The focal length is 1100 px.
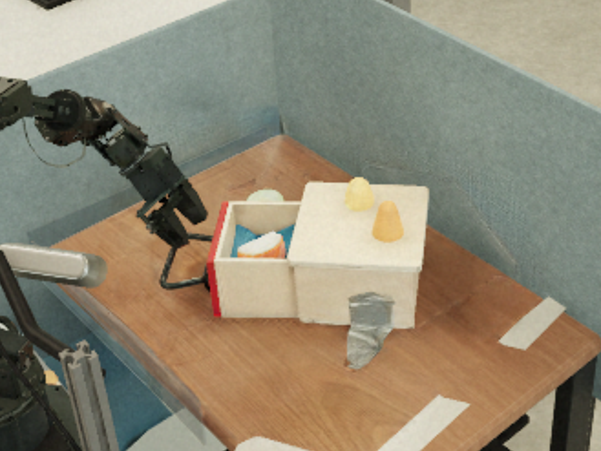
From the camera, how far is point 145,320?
1317mm

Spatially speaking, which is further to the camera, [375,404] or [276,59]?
[276,59]

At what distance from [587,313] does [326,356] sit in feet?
1.002

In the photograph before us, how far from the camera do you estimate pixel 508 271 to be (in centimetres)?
134.9

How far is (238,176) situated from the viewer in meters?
1.528

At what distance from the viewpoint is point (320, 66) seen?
147.5 cm

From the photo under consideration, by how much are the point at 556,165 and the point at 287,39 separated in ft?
1.559

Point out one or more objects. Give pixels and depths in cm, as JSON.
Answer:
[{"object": "wooden drawer box", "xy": [342, 293], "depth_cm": 125.7}]

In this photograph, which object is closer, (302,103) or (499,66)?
(499,66)

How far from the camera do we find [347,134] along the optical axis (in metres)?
1.496

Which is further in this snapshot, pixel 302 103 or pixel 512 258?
pixel 302 103

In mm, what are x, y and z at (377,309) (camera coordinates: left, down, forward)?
(-88, 95, 1264)

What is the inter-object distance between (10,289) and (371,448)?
0.464m

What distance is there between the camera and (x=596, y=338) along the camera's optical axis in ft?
4.082

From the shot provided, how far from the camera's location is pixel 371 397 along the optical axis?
120.1 cm

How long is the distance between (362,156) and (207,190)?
0.706 ft

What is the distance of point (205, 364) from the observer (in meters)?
1.256

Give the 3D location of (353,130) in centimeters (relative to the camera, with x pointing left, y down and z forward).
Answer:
(-7.2, -12.8, 148.2)
